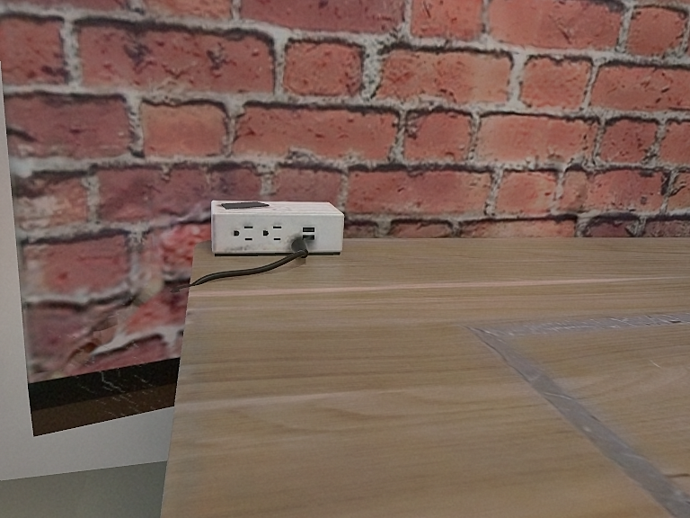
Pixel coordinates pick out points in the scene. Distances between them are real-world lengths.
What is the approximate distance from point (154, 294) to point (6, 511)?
1.093 metres

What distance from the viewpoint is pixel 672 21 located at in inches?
25.72

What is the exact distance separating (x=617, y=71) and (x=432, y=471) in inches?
24.89

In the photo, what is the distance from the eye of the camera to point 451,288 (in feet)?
1.549

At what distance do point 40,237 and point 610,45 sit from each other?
71.2 centimetres

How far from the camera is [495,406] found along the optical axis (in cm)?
28.5

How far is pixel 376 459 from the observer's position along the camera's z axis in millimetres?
236

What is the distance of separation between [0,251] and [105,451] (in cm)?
61.5

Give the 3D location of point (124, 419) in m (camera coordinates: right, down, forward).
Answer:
(-0.612, 0.445, 1.387)

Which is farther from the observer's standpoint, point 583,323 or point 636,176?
point 636,176

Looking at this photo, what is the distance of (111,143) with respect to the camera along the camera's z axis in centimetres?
52.2

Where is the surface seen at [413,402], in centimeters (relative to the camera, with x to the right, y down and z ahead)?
(3.9, 8.1, 28.4)

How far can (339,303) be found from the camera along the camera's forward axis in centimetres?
41.7

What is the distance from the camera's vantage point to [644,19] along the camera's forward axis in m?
0.643

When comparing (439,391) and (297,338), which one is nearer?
(439,391)

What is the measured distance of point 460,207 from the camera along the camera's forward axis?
660mm

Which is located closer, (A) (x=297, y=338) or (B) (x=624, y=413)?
(B) (x=624, y=413)

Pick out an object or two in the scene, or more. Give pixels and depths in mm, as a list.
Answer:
- white box (244, 235): 515 mm
